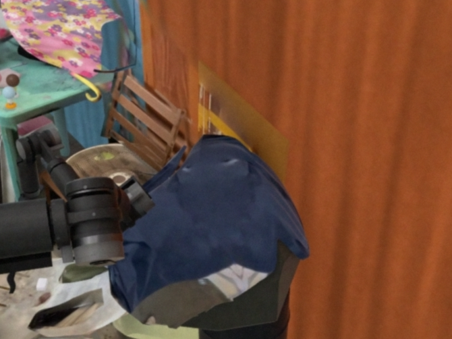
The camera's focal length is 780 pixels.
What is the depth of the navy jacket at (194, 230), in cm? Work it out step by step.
Real span ≈ 52.1 cm
Edge pixels: (109, 280), (280, 181)
Span in pixels = √((280 - 109)² + (280 - 181)²) = 198 px
Depth = focal length · real span / span in pixels = 780 · 52.1 / 198 = 205.2 cm
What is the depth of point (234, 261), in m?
1.96
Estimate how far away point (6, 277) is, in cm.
229.2
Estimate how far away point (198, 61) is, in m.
2.44
